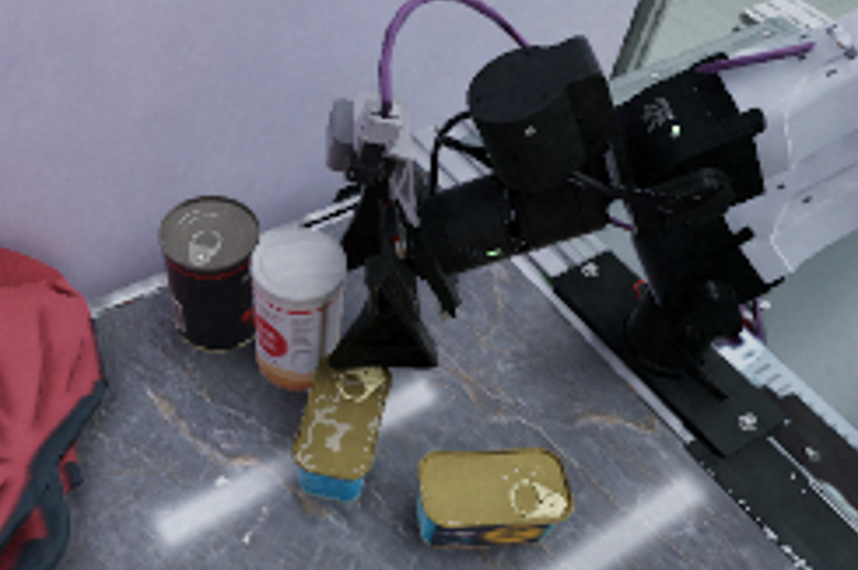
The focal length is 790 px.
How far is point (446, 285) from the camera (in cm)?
51.5
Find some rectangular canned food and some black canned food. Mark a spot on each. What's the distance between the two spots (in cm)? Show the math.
Rectangular canned food: pixel (351, 442), depth ≈ 54.1 cm
Black canned food: pixel (204, 274), depth ≈ 56.2 cm
Gap across the image ≈ 15.6 cm
Depth gap = 56.2 - 54.1 = 2.1 cm
Total distance = sqrt(gap across the image^2 + depth gap^2) = sqrt(15.6^2 + 2.1^2) = 15.7 cm
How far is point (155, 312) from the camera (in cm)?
66.0
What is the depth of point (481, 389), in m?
0.629
